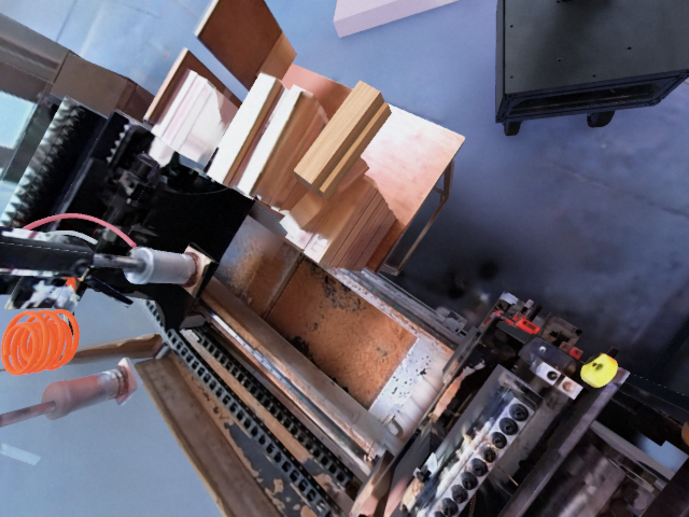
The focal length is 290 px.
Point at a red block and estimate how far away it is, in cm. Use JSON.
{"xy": [524, 320], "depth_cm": 75.8}
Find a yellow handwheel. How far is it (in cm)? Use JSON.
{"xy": [603, 369], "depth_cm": 40.3}
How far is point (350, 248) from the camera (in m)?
0.624
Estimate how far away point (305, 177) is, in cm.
45.6
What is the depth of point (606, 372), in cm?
40.1
